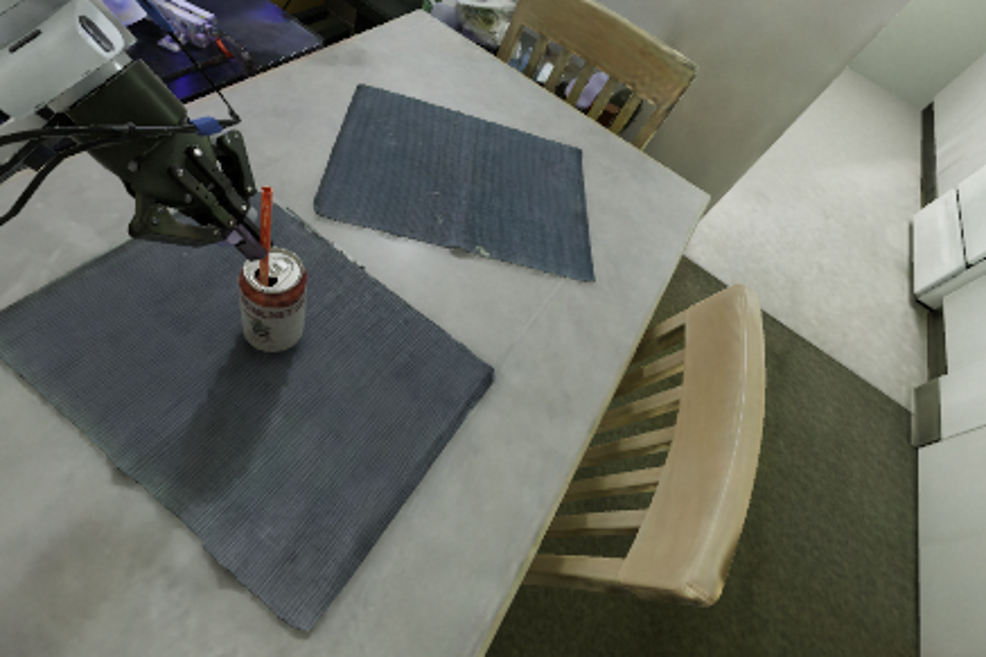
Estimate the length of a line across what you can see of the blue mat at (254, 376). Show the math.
Physical size ≈ 44.4 cm
Edge pixels: (110, 248), (401, 506)
Apparent size = √((401 - 110)² + (506 - 248)²) = 389 px
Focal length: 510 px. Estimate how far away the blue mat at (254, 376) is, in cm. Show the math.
Depth = focal length × physical size / apparent size = 510 × 44.4 / 389 = 58.2 cm
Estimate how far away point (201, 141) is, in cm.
42.1
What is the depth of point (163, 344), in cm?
54.7
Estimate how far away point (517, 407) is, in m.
0.625
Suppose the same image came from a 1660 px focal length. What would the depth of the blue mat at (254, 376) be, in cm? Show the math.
Depth = focal length × physical size / apparent size = 1660 × 44.4 / 389 = 189.5 cm
